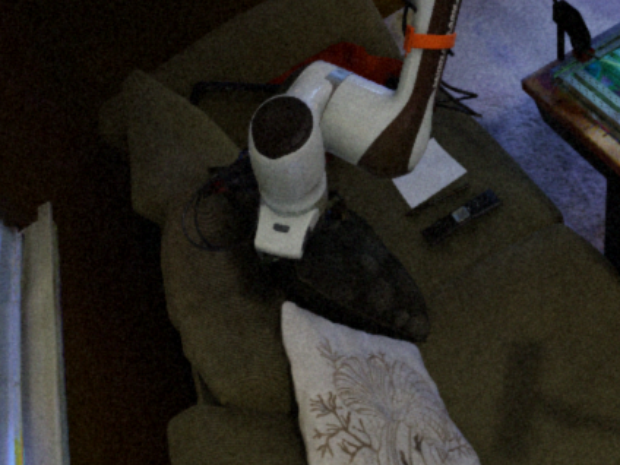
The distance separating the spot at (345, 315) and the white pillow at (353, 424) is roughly 26 centimetres.
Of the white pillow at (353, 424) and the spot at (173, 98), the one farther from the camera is the spot at (173, 98).
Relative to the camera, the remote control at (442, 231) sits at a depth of 141 centimetres.
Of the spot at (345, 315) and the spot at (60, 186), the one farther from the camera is the spot at (60, 186).
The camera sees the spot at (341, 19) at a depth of 170 centimetres.
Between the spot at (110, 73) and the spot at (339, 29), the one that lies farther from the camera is the spot at (110, 73).
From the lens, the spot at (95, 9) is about 213 centimetres away.
